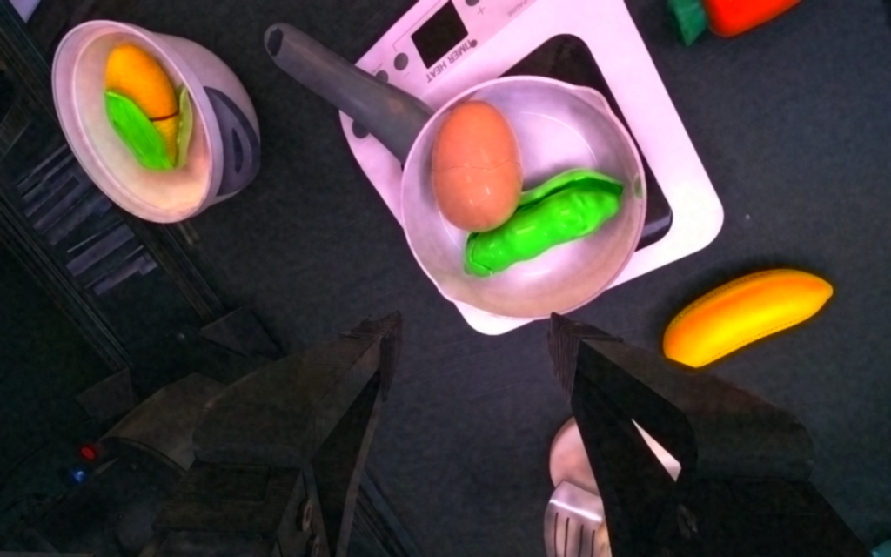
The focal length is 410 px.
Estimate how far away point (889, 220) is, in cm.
21.3
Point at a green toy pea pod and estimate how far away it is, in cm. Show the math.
Location: (534, 226)
Opposite edges: (463, 264), (614, 194)
Size in the image = sqrt((614 - 463)^2 + (264 - 194)^2) = 166 px
True size: about 8.1 cm
Depth = focal length * true size / size in the image = 410 * 8.1 / 166 = 20.0 cm
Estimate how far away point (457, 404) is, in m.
0.349
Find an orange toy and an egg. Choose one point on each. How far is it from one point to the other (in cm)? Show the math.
Orange toy: pixel (131, 73), depth: about 25.5 cm
Egg: pixel (483, 171), depth: about 17.6 cm
Gap in the image plane: about 22.4 cm
Depth gap = 25.5 - 17.6 = 7.9 cm
Distance = sqrt(gap in the image plane^2 + depth gap^2) = sqrt(22.4^2 + 7.9^2) = 23.8 cm
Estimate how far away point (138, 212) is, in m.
0.283
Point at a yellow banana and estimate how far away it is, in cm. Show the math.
Location: (734, 316)
Opposite edges: (730, 281), (756, 339)
Size in the image = sqrt((756 - 730)^2 + (339 - 281)^2) = 64 px
True size: about 3.4 cm
Depth = focal length * true size / size in the image = 410 * 3.4 / 64 = 21.8 cm
